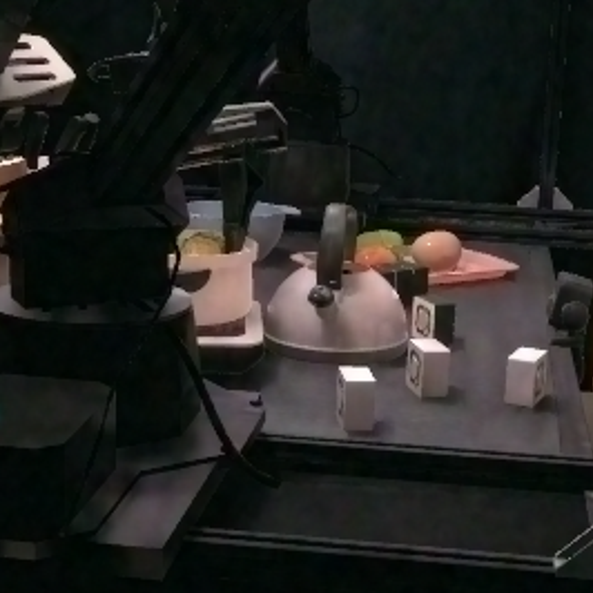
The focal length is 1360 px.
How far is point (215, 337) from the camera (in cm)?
104.2
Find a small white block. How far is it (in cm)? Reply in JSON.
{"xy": [348, 400], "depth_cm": 93.6}
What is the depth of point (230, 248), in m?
1.077
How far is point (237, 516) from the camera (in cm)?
79.3
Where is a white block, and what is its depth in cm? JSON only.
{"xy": [529, 362], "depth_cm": 100.4}
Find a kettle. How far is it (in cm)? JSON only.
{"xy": [308, 328], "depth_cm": 110.1}
